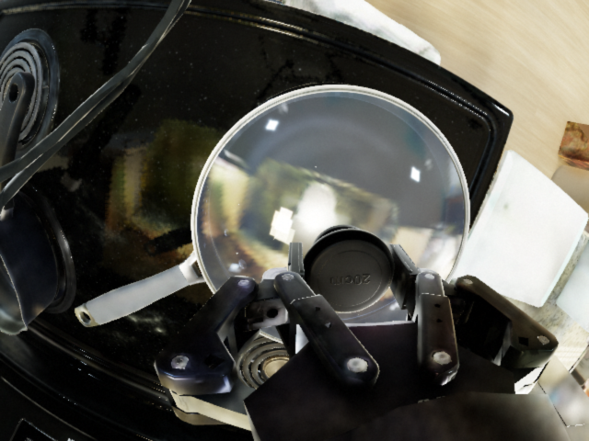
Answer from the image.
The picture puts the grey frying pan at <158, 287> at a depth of 23.7 centimeters.
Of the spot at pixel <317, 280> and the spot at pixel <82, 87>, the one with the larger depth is the spot at pixel <82, 87>.
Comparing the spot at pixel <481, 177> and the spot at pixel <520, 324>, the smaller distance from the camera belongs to the spot at pixel <520, 324>.
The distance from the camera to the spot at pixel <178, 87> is 25.2 centimeters.
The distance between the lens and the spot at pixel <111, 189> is 28.7 centimeters.
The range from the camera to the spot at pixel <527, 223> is 34.1 centimeters.
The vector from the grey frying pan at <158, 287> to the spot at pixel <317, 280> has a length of 16.5 centimeters.
